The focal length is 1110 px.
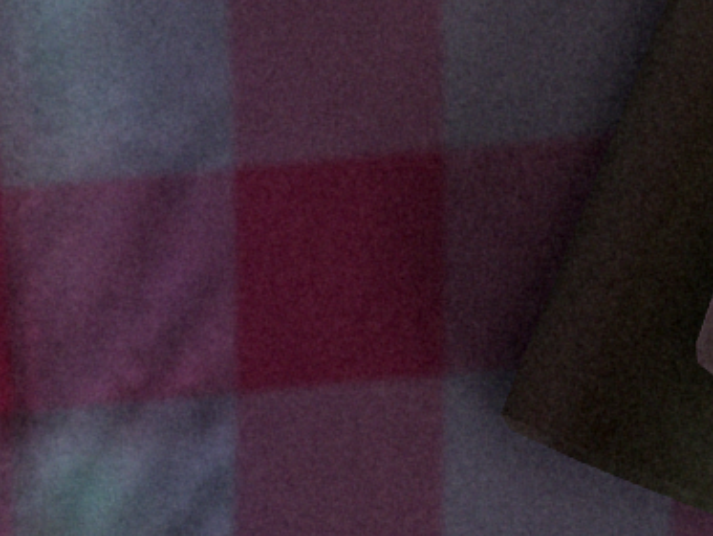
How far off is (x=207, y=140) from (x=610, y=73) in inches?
2.09

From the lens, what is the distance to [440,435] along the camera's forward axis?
149 millimetres

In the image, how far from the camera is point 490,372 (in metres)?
0.150

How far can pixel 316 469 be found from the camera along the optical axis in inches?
5.79

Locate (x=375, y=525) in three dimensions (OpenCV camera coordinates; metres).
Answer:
(0.003, 0.034, 0.148)

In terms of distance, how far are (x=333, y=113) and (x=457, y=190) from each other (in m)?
0.019

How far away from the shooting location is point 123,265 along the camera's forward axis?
0.145 m

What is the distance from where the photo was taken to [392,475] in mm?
148

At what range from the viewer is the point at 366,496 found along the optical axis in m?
0.148

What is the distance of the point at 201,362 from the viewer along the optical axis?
14.6 cm

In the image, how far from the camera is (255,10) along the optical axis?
5.83 inches

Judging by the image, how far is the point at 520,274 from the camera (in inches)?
5.93

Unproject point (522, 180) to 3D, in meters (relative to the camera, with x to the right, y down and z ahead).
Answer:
(0.021, -0.011, 0.151)

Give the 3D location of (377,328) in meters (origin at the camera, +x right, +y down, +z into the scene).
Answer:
(0.003, 0.008, 0.149)
